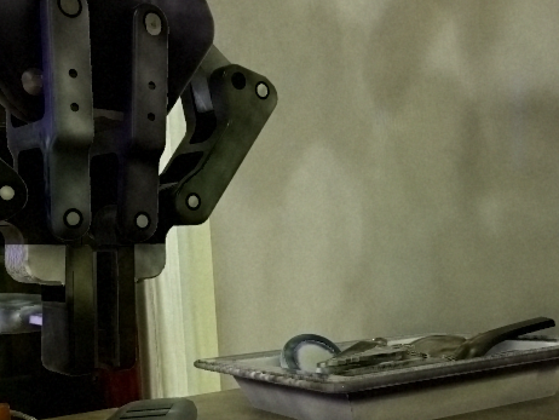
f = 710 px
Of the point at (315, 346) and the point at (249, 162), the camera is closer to the point at (315, 346).
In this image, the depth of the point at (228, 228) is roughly 0.75 m.
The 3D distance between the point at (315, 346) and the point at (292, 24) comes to 0.36 m.
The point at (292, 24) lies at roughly 0.65 m from the camera.
